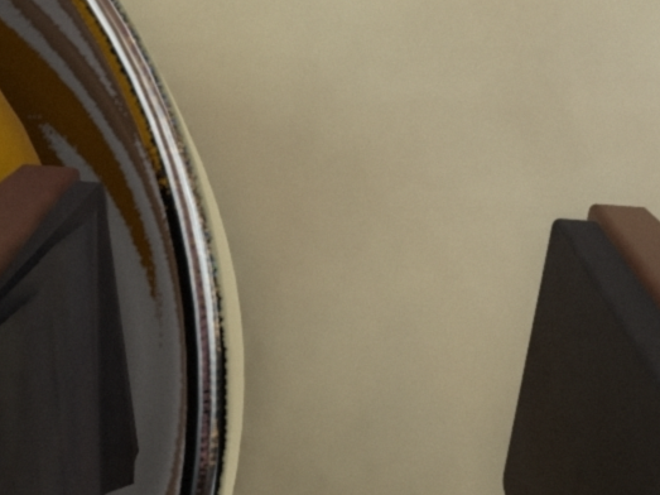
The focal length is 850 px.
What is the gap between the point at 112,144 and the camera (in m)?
0.09

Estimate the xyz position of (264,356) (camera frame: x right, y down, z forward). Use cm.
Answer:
(-1.0, 1.6, 12.4)

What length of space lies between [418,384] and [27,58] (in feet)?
0.23

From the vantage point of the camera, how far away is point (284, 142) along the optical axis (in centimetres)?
12.7

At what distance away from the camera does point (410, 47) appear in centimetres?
12.9

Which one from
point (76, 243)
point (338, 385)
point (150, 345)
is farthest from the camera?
point (338, 385)

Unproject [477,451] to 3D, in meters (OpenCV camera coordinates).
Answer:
(0.022, 0.030, 0.123)

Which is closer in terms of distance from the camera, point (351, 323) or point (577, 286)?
point (577, 286)

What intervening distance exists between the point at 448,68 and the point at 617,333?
87mm

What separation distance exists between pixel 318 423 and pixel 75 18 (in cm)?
7.2

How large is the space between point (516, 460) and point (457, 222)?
62 mm

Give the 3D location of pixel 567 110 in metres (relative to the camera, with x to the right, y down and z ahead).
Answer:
(0.036, -0.021, 0.129)

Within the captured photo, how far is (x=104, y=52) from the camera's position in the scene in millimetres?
61

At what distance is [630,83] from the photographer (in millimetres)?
130

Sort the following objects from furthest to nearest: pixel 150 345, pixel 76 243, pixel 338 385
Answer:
pixel 338 385 > pixel 150 345 > pixel 76 243

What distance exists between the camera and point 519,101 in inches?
5.07

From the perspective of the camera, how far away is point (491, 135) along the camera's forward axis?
0.13 meters

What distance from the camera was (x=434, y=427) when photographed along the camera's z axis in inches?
4.85

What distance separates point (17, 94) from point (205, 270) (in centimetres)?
5.2

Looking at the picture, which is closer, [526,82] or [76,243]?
[76,243]

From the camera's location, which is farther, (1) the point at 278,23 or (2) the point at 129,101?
(1) the point at 278,23

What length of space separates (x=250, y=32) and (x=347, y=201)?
30mm

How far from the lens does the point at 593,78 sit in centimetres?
12.9
